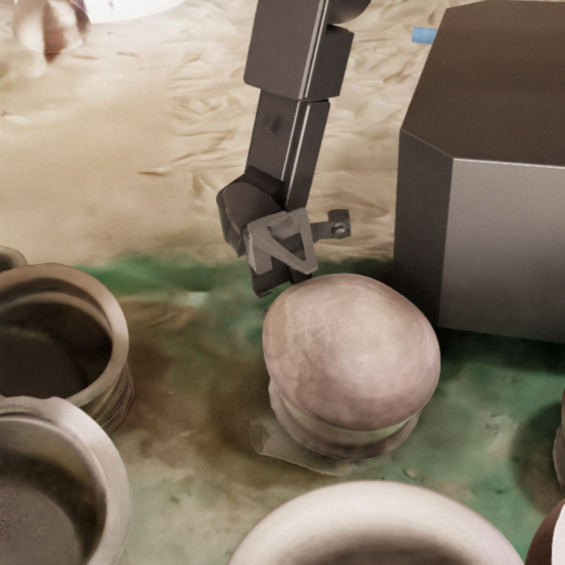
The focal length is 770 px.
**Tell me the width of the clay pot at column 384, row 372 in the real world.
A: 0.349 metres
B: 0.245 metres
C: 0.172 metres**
C: 0.172 metres

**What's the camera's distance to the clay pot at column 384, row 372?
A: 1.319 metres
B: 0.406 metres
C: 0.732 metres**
C: 0.732 metres

